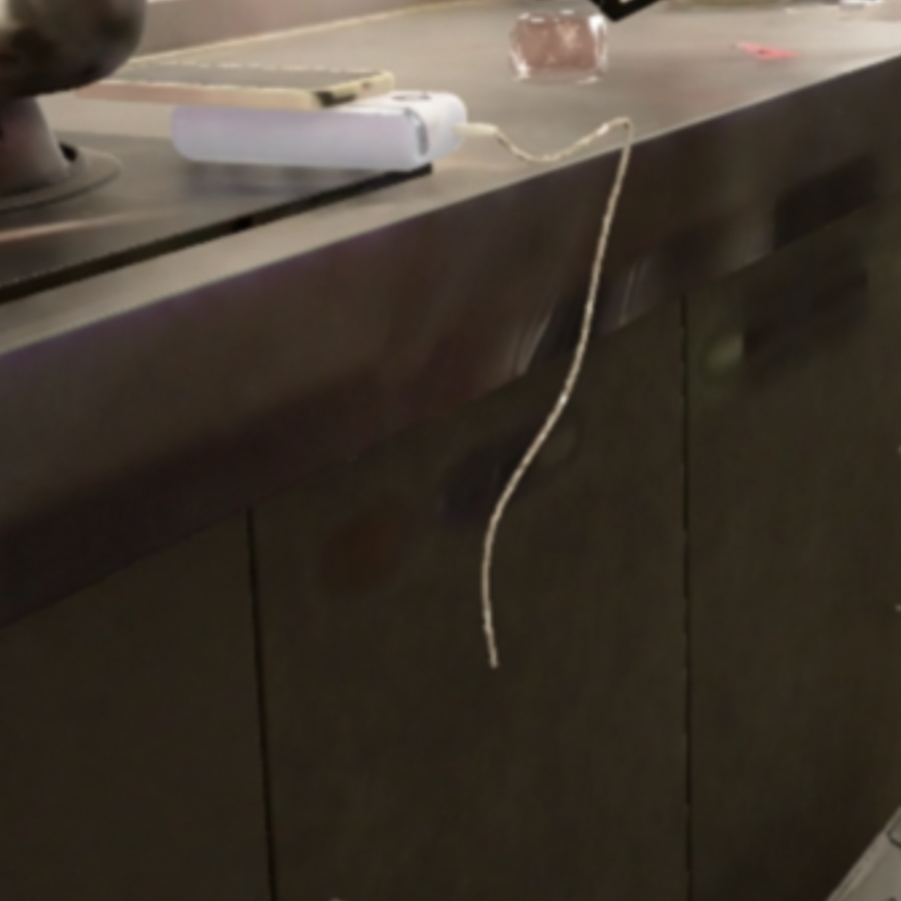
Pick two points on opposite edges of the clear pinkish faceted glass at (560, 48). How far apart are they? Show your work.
True span ≈ 6.8 cm
Opposite edges: (509, 48), (605, 48)
Span in the image = 605 - 509 = 96 px
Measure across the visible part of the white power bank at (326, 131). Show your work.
True span ≈ 17.6 cm
Opposite edges: (171, 131), (496, 131)
Span in the image = 496 - 171 = 325 px
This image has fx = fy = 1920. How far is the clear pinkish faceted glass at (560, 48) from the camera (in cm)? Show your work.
Depth = focal length × true span / span in the image = 1920 × 6.8 / 96 = 136.0 cm
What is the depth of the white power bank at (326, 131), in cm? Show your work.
Depth = focal length × true span / span in the image = 1920 × 17.6 / 325 = 104.0 cm
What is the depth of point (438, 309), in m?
0.940
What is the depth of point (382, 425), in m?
0.909
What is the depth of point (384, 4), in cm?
189.4
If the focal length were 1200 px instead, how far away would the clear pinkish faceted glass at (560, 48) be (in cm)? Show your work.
Depth = focal length × true span / span in the image = 1200 × 6.8 / 96 = 85.0 cm
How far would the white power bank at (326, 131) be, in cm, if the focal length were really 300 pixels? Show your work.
Depth = focal length × true span / span in the image = 300 × 17.6 / 325 = 16.2 cm
